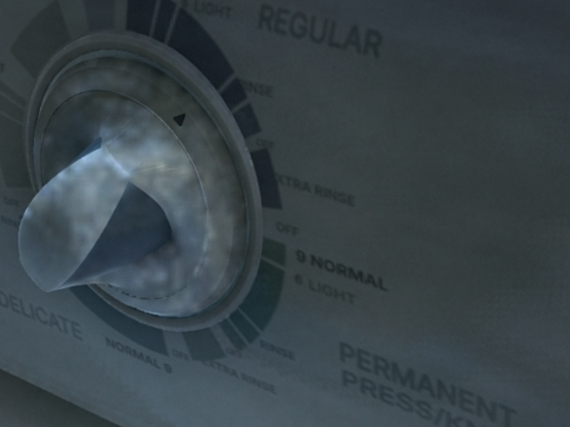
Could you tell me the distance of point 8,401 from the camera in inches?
16.08

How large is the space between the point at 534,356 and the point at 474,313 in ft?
0.047

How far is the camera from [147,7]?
0.972 ft

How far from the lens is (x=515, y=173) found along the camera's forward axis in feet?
0.832

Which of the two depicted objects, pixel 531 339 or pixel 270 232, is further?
pixel 270 232

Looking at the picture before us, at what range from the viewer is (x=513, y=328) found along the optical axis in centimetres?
26.5

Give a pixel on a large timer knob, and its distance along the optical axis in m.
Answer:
[116, 139], 0.286 m

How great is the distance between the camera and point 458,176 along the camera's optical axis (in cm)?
26.1

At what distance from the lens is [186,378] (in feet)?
1.100

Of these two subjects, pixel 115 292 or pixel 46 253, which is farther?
pixel 115 292

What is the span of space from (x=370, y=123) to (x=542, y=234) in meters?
0.041

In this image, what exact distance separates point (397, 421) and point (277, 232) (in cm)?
4.9

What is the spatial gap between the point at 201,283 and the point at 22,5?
3.18 inches

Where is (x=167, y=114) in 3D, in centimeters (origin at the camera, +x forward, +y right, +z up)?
(29.3, -2.6, 2.2)

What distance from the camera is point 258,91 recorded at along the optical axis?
0.931ft

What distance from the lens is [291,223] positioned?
29.0 cm

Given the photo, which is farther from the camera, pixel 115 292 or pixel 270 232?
pixel 115 292

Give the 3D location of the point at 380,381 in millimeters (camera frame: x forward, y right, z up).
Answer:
(292, 21, -37)
